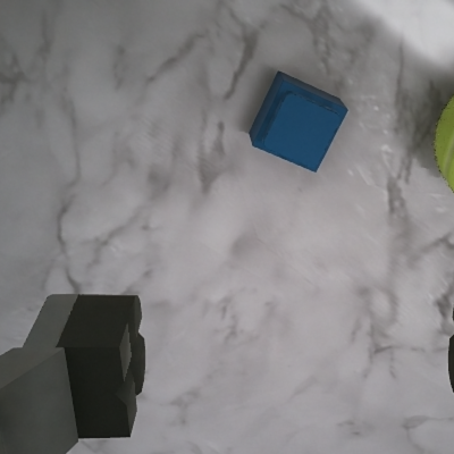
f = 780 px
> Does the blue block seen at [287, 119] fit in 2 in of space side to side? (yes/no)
Yes.
